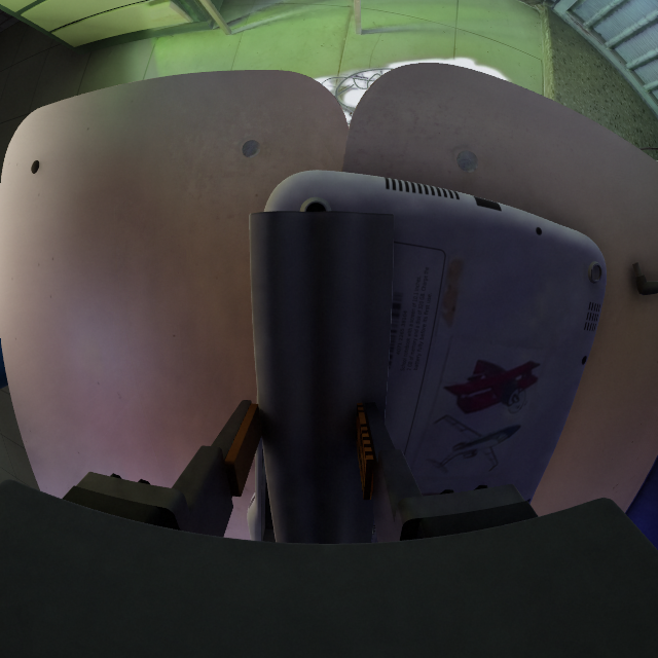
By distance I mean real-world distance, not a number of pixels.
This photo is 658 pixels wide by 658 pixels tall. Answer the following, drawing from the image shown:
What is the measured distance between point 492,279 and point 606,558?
0.138 meters

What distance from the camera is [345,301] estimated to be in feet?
0.359

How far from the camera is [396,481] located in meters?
0.072

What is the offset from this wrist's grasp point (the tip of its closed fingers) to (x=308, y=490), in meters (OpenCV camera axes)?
(0.000, 0.034, 0.004)

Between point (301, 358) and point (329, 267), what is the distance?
0.106 feet

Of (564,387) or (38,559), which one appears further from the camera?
(564,387)

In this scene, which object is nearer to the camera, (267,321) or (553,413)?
(267,321)

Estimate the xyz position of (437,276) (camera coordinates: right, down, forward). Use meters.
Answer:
(0.050, -0.025, 0.148)

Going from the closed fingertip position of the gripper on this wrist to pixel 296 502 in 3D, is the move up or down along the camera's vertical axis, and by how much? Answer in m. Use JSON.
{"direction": "down", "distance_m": 0.039}

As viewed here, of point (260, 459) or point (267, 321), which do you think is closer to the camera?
point (267, 321)

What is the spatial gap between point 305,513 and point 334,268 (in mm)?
105

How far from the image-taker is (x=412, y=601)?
0.103 ft

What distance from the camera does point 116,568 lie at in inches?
1.27

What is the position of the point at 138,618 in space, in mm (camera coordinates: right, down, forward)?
(-24, 36, 25)

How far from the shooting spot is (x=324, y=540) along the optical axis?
0.455 feet

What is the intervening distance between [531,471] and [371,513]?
12.2 cm

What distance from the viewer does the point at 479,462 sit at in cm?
17.4

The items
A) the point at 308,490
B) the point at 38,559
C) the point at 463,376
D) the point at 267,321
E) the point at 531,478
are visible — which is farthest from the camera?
the point at 531,478

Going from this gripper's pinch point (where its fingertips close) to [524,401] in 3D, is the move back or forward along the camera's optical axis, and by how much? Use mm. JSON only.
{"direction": "forward", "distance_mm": 40}

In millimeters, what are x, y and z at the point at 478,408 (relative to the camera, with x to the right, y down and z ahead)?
(81, 43, 165)

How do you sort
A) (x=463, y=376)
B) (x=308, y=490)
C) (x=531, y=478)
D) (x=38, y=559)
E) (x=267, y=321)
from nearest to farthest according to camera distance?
(x=38, y=559) < (x=267, y=321) < (x=308, y=490) < (x=463, y=376) < (x=531, y=478)

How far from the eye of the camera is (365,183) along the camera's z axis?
0.464 ft

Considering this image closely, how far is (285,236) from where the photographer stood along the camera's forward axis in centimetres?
10.1

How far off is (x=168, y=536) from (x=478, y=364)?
156mm

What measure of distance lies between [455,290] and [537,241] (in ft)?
0.177

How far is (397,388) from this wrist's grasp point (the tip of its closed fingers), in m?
0.056

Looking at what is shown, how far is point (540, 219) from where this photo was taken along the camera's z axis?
145 mm
